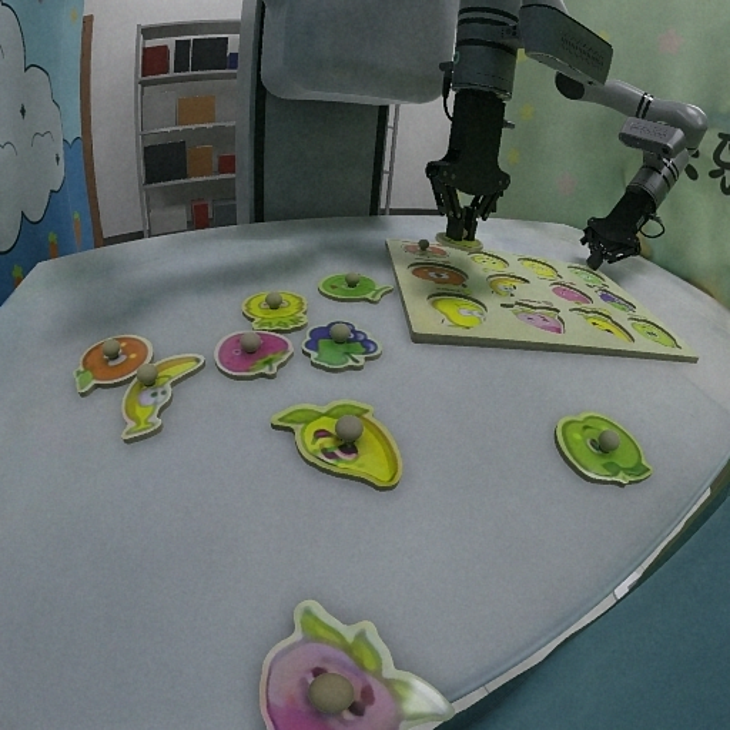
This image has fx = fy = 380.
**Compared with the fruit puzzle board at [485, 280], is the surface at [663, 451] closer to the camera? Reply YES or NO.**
YES

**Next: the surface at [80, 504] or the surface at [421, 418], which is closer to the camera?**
the surface at [80, 504]

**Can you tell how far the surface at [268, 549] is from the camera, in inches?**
approx. 4.9 in

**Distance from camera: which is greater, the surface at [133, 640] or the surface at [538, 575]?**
the surface at [538, 575]

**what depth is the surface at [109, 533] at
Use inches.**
approx. 4.6 in

